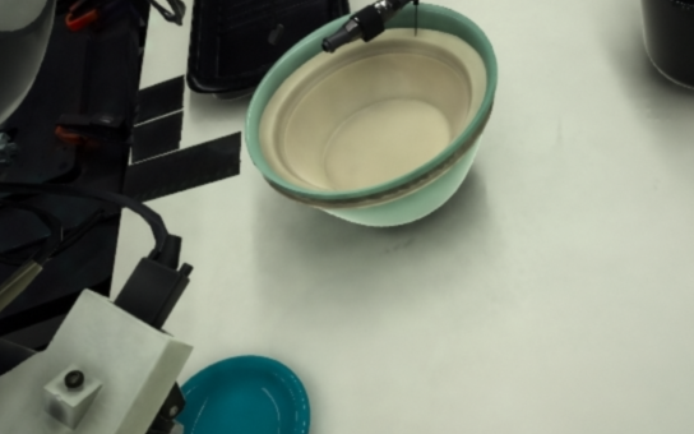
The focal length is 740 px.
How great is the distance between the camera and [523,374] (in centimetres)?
41.1

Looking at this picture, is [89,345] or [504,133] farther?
[504,133]

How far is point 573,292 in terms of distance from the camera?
431 mm

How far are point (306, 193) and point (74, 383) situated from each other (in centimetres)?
22.1

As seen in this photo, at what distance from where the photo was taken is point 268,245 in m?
0.534

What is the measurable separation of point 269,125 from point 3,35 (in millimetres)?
301

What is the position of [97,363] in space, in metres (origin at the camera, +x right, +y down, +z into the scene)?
(-0.078, 0.046, 0.233)

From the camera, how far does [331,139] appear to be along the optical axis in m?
0.516

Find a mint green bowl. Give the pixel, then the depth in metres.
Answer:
(461, 28), 0.478 metres

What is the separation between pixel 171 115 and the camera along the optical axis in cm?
66.9

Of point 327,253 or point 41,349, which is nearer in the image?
point 327,253

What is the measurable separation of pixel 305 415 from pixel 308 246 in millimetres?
132

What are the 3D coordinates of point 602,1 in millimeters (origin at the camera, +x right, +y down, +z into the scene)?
(201, -169, 574)

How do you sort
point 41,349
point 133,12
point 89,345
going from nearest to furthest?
point 89,345 → point 133,12 → point 41,349

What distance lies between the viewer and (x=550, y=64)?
552 millimetres

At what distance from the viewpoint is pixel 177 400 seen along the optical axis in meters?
0.375

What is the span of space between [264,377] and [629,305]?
0.221m

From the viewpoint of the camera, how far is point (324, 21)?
678mm
